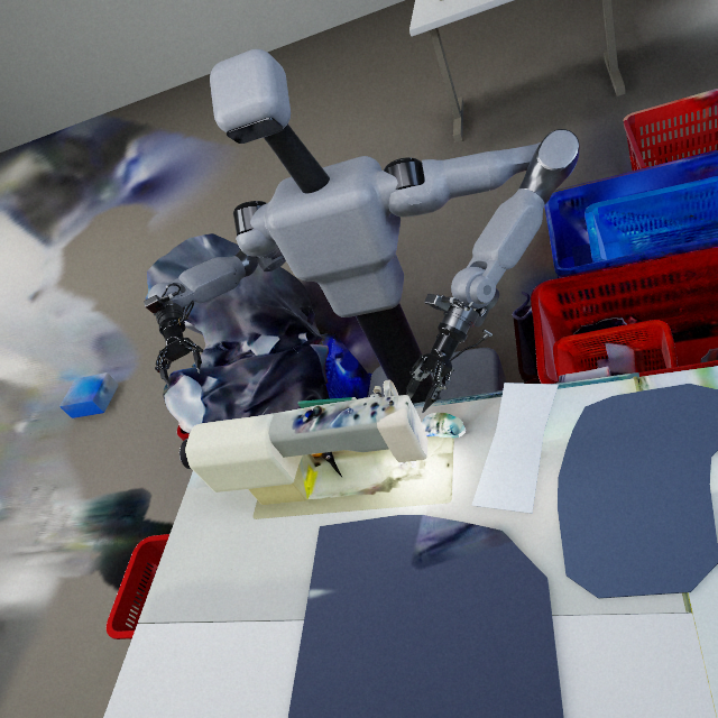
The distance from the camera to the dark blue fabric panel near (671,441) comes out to 123 cm.
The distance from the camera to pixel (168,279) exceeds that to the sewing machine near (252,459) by 120 cm.
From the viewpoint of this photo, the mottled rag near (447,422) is 144 cm away.
